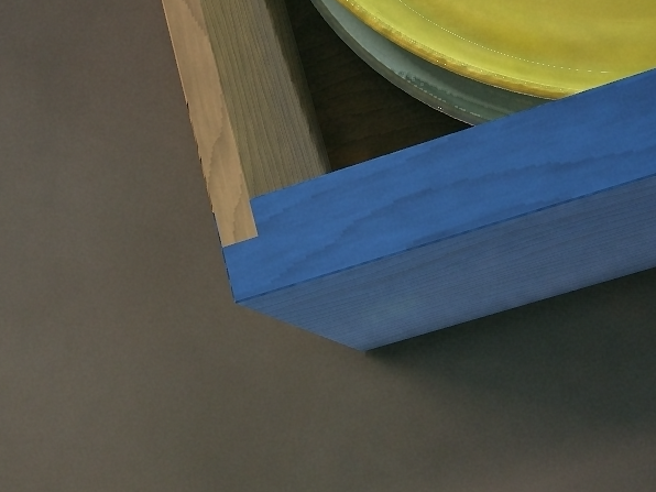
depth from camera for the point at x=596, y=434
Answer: Its depth is about 8.1 inches.
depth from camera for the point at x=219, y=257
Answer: Its depth is about 9.2 inches.
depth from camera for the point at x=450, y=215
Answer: Its depth is about 4.4 inches.
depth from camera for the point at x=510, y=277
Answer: Its depth is about 6.4 inches.
